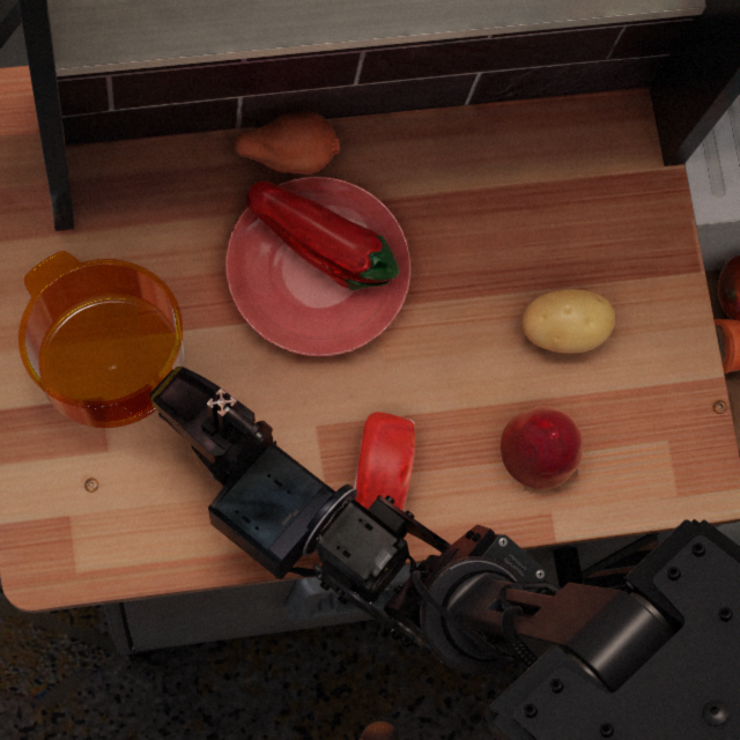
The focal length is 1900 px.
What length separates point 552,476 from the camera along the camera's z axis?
96.7cm

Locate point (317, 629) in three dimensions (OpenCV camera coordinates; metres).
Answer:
(-0.041, 0.204, 1.491)

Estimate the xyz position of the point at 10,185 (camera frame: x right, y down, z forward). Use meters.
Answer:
(-0.189, -0.097, 0.997)

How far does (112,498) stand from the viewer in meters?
0.97

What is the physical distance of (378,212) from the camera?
1.00 metres

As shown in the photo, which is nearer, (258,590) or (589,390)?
(589,390)

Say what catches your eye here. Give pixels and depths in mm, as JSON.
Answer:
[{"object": "orange pear-shaped vegetable", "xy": [287, 135], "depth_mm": 985}, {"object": "clear amber pot", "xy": [111, 354], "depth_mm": 971}, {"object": "red pepper", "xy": [371, 283], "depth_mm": 987}, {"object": "yellow potato", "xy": [576, 315], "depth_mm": 978}, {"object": "dark red rounded toy", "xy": [538, 451], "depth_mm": 951}]

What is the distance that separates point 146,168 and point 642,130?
271 mm

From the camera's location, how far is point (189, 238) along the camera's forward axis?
1.00m

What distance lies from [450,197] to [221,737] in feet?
1.98

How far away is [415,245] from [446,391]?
3.18 inches

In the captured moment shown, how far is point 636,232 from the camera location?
1.03 meters

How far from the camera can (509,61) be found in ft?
3.21

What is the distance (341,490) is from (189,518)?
0.362ft

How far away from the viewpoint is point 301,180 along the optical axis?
3.288 ft

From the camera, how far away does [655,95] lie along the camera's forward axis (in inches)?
40.80

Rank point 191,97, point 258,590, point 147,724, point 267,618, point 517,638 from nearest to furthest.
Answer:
point 517,638
point 191,97
point 258,590
point 267,618
point 147,724

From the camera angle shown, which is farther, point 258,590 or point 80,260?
point 258,590
